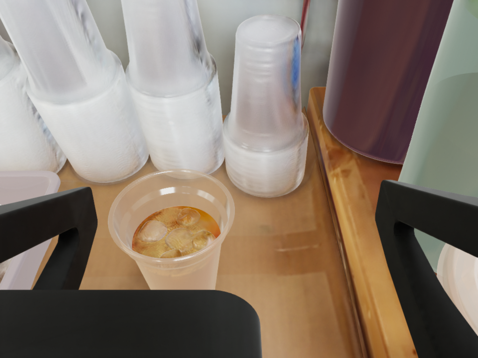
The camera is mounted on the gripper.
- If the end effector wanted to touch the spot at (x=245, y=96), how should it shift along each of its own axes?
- Right: 0.3 in, down: 1.5 in, forward: 10.0 in.
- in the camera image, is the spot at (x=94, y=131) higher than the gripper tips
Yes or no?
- Yes.
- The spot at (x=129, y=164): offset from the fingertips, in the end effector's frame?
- Left: 4.8 in, down: 5.1 in, forward: 11.7 in.
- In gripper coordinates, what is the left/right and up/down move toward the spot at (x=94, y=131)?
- Left: 5.5 in, down: 3.0 in.
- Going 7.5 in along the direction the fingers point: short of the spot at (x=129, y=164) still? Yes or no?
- Yes.
